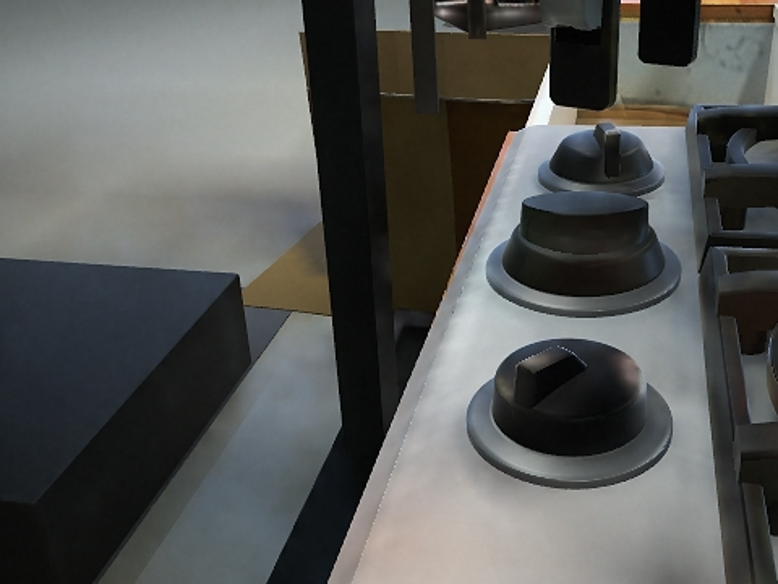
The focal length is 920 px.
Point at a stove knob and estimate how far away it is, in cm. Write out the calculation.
Pixel: (598, 245)
Opposite edges: (507, 244), (659, 244)
Size in the image = 659 - 507 = 152 px
Physical size ≈ 4.5 cm
Distance from the camera = focal length × physical size / size in the image = 920 × 4.5 / 152 = 27.2 cm
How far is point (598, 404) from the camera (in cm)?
20.1
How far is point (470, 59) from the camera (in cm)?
156.9
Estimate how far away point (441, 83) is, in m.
1.606
